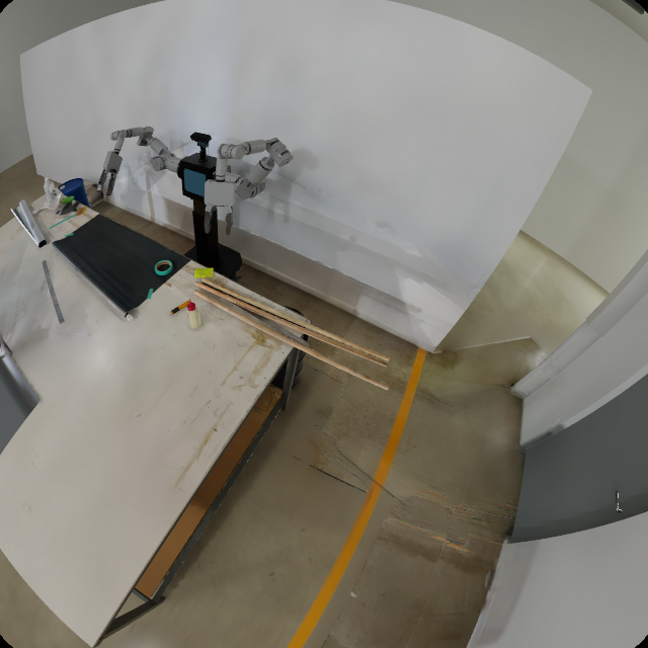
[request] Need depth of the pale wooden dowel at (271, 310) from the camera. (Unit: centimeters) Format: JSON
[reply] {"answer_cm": 135.4}
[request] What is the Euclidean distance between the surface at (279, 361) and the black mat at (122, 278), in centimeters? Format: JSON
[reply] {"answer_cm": 92.7}
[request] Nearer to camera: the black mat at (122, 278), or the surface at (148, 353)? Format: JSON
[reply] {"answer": "surface at (148, 353)"}
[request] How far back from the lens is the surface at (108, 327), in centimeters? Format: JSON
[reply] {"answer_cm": 114.5}
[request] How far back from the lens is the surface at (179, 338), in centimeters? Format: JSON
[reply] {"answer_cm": 119.5}
